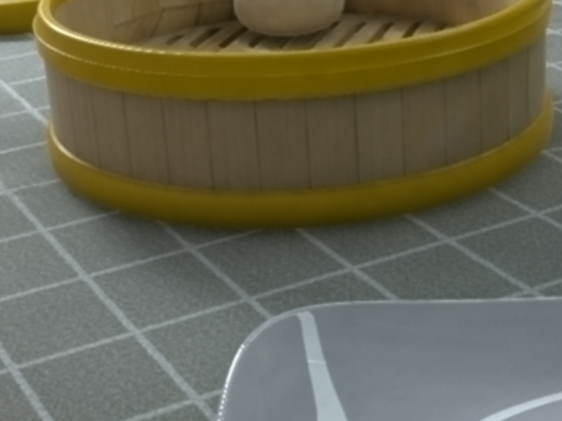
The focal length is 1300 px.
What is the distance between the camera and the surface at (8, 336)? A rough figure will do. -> 0.42 meters
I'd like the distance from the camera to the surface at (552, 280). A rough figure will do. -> 0.43 meters
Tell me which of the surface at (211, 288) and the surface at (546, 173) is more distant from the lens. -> the surface at (546, 173)
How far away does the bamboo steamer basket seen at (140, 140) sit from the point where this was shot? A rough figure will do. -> 0.49 meters
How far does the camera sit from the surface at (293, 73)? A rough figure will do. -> 0.45 meters
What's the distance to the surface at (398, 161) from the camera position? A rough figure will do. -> 0.48 meters
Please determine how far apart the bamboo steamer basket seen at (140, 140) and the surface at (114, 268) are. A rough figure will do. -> 0.05 meters
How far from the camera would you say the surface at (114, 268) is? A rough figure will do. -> 0.46 meters
